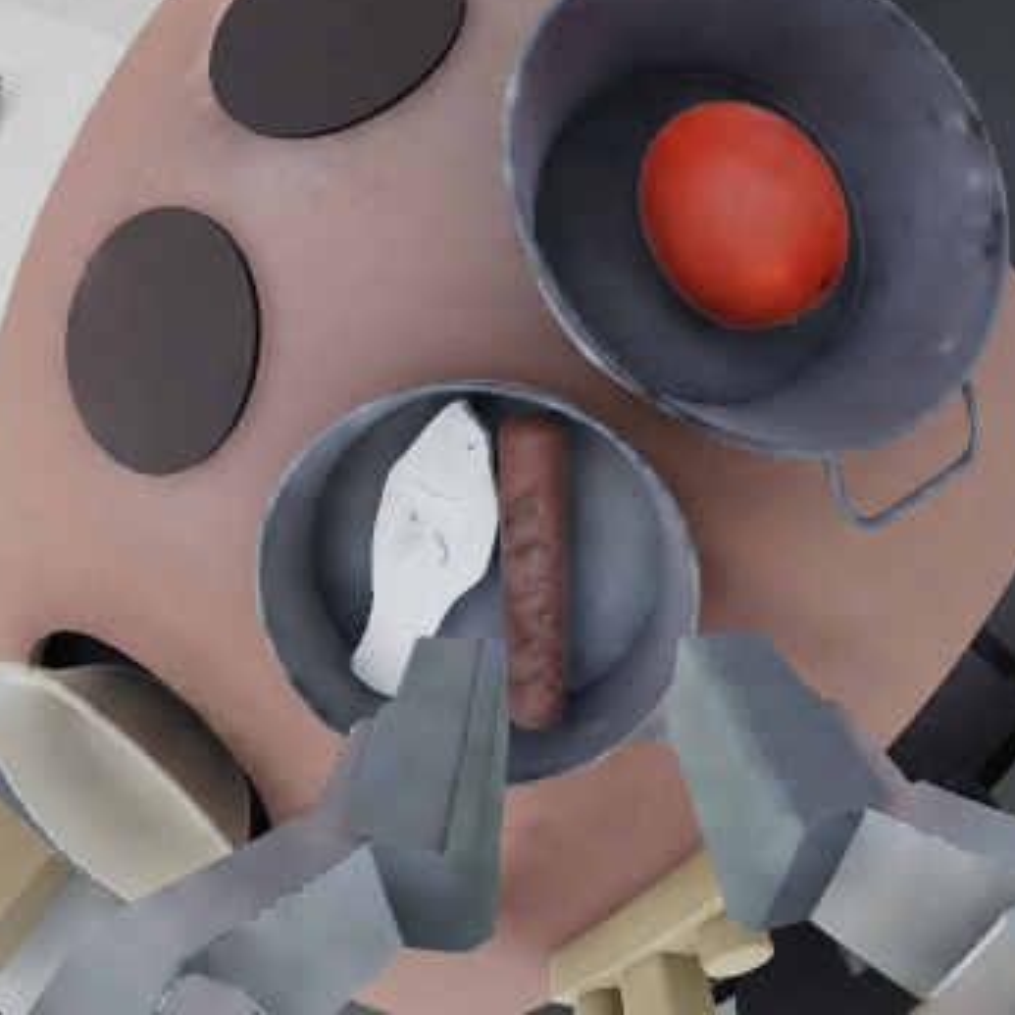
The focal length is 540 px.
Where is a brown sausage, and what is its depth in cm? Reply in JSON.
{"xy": [525, 525], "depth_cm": 14.3}
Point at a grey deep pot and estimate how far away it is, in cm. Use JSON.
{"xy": [887, 125], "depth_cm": 11.1}
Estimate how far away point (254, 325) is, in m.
0.155
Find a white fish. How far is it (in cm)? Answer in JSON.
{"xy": [454, 478], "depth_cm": 14.8}
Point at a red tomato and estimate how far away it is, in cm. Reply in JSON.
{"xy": [710, 228], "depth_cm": 10.8}
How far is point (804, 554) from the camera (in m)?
0.172
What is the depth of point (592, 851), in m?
0.197
